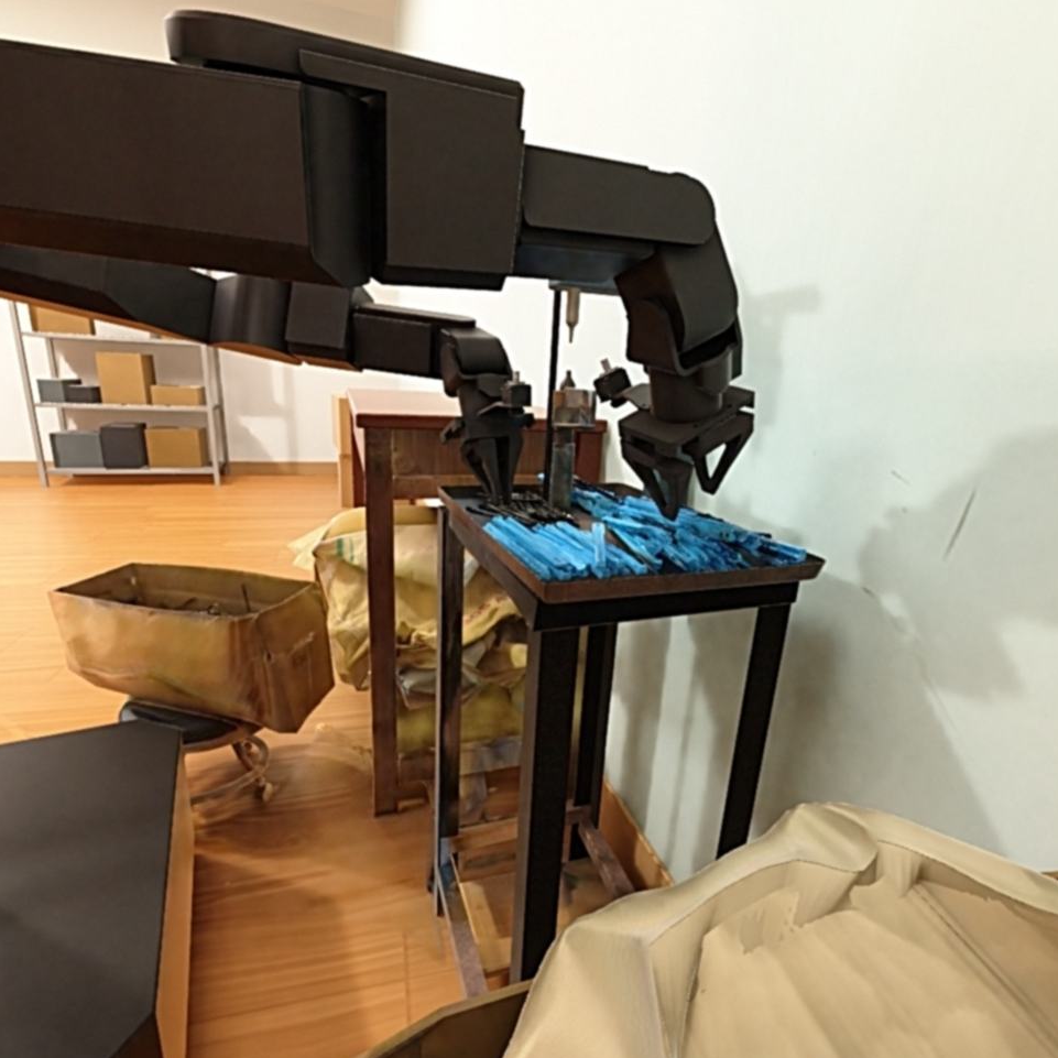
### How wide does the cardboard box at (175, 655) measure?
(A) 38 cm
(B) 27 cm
B

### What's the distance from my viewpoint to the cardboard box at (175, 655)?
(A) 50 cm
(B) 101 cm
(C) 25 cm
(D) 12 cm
B

